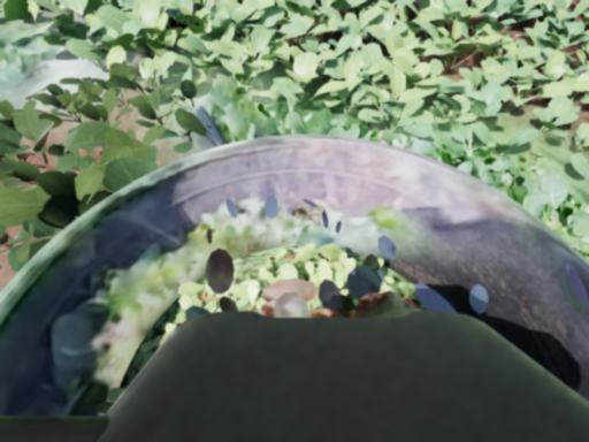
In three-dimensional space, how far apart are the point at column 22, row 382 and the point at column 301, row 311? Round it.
18 centimetres
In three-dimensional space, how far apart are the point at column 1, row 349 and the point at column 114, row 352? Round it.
10 centimetres
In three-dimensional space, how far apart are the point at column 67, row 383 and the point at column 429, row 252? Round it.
29 centimetres
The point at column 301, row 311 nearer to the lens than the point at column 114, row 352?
yep
